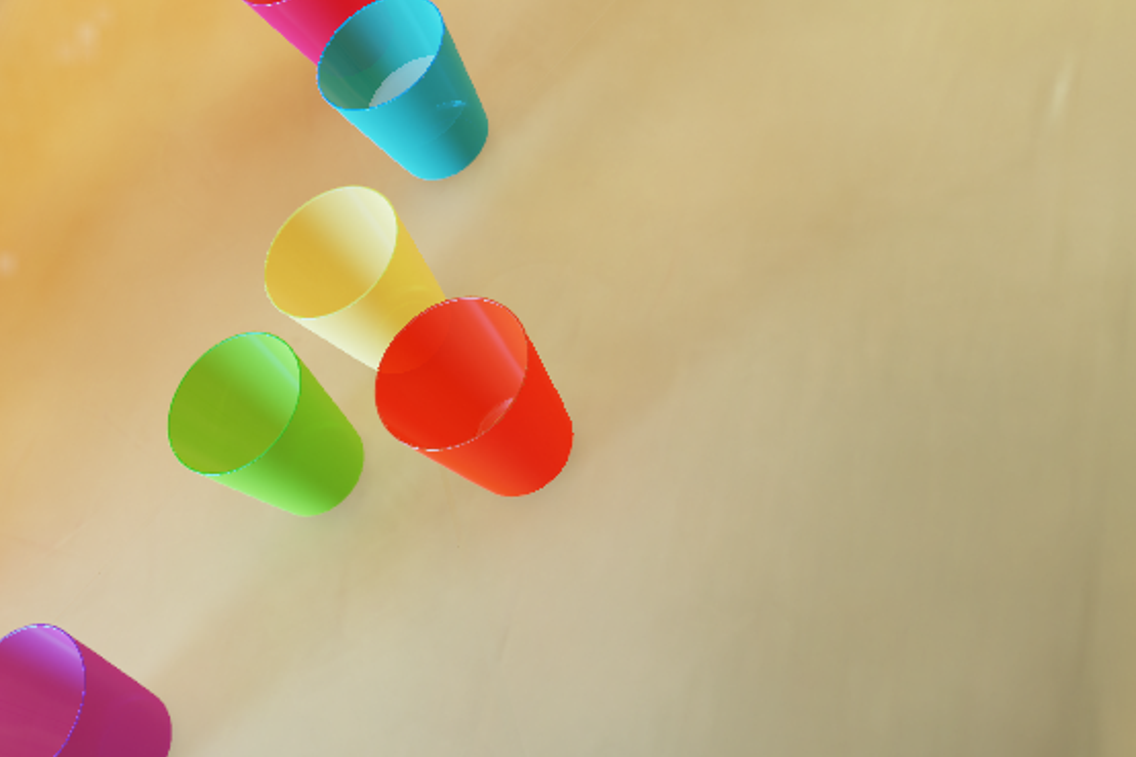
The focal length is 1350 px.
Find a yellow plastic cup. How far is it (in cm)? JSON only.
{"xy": [366, 263], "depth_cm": 73.4}
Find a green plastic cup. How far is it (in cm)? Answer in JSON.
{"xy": [224, 411], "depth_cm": 70.0}
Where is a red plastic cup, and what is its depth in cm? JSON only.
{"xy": [505, 425], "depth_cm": 58.8}
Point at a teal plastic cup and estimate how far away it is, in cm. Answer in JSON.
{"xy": [441, 132], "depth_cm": 73.7}
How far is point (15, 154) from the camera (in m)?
0.976
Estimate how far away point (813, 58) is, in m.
0.704
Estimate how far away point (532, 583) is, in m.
0.638
